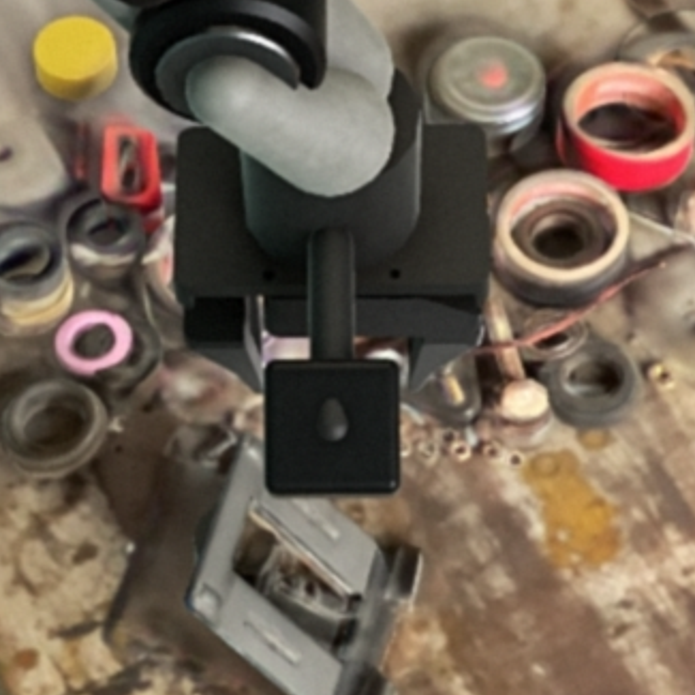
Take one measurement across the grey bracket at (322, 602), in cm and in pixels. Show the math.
Real span: about 8.0 cm
Opposite edges: (201, 518), (389, 648)
Span in pixels = sqrt((389 - 201)^2 + (648 - 518)^2) = 229 px
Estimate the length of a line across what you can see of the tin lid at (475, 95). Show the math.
Real span: about 4.5 cm
Opposite edges: (425, 95), (544, 95)
Span in pixels = 544 - 425 = 119 px
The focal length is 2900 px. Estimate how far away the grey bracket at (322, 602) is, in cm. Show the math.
Depth = focal length * real span / span in pixels = 2900 * 8.0 / 229 = 101.3 cm
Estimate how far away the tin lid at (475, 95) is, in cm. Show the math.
Depth = focal length * real span / span in pixels = 2900 * 4.5 / 119 = 109.7 cm
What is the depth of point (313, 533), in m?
0.988
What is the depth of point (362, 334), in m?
0.946
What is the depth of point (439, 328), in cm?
94.5
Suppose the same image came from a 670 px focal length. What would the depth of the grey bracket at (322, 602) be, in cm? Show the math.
Depth = focal length * real span / span in pixels = 670 * 8.0 / 229 = 23.4 cm
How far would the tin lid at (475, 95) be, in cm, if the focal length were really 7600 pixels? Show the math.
Depth = focal length * real span / span in pixels = 7600 * 4.5 / 119 = 287.4 cm
